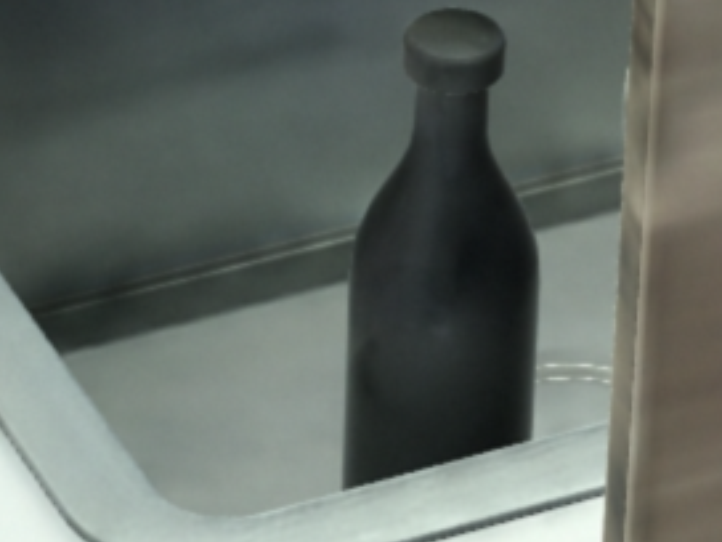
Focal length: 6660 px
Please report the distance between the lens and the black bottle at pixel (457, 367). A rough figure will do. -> Around 43 inches.
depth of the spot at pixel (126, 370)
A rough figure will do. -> Around 47 inches.
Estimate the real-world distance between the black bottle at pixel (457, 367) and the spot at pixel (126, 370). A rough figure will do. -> Around 4 inches.
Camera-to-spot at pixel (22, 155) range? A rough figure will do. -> Around 47 inches.
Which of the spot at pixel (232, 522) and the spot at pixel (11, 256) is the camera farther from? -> The spot at pixel (11, 256).
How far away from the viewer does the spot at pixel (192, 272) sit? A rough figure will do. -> Around 48 inches.
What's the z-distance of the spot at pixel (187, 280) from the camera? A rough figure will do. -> Around 48 inches.
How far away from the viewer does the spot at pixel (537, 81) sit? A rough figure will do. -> Around 48 inches.
